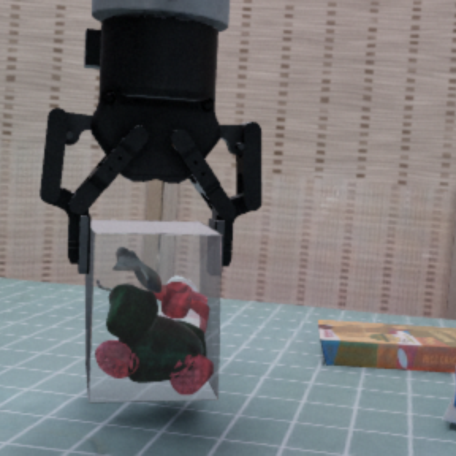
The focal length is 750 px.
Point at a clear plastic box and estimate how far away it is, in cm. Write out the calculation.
Pixel: (152, 338)
Endpoints: (153, 220), (153, 401)
Size in pixels = 401 - 220 = 181 px
Real size ≈ 12.1 cm
Distance = focal length × real size / size in pixels = 750 × 12.1 / 181 = 50.1 cm
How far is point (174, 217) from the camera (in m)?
1.22
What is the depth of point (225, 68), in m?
1.21
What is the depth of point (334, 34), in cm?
120.7
